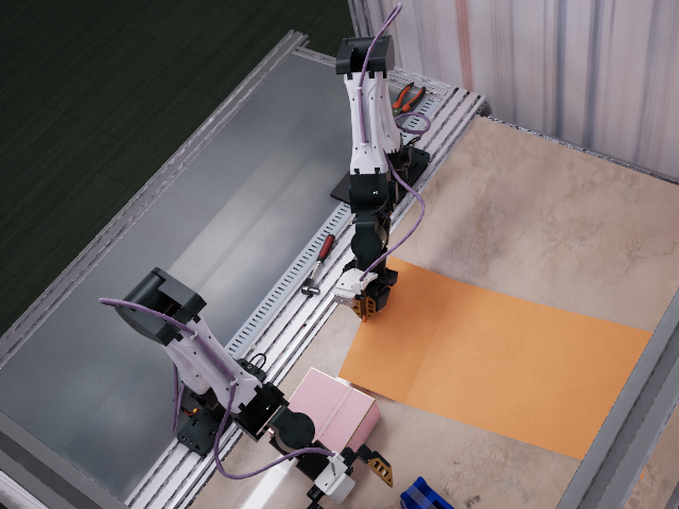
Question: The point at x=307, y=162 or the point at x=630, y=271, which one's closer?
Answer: the point at x=630, y=271

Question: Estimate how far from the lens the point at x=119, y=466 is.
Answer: 5.3 ft

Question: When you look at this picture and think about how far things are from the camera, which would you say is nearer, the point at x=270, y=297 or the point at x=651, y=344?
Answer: the point at x=651, y=344

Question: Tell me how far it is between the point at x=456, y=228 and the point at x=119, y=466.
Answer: 2.7 ft

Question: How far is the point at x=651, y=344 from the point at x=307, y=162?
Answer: 4.9 ft

